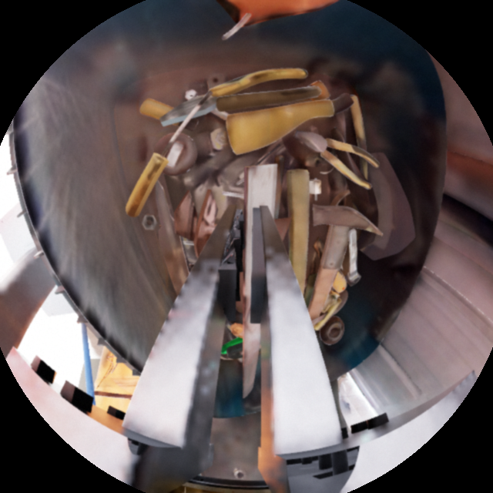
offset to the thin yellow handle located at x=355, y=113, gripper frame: Right 0.15 metres, up 0.11 metres, forward 0.18 metres
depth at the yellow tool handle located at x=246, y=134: 0.16 metres
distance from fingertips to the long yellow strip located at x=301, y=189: 0.15 metres
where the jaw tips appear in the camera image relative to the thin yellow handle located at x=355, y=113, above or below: Below
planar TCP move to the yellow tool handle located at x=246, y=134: Left 0.00 metres, up 0.05 metres
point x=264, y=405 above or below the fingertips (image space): Below
